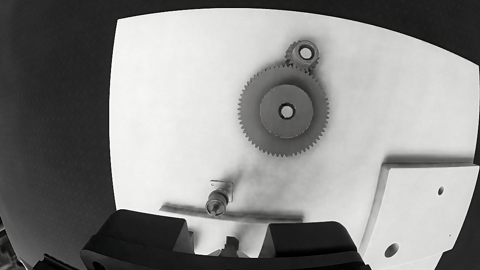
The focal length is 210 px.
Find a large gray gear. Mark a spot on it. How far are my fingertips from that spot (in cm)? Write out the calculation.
Where the fingertips would meet: pixel (228, 254), depth ≈ 13.9 cm
Large gray gear: pixel (295, 87), depth ≈ 12.5 cm
Ahead = object depth - fingertip depth = 12.5 - 13.9 = -1.4 cm
Right of the fingertips ≈ 4.2 cm
Down from the fingertips ≈ -11.7 cm
Total distance = √(ahead² + right² + down²) = √((-1.4)² + 4.2² + (-11.7)²) = 12.5 cm
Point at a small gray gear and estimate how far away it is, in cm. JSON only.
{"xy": [293, 51], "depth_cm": 12.8}
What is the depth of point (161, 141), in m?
0.159
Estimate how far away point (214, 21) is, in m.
0.144
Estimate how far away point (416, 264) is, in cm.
15.1
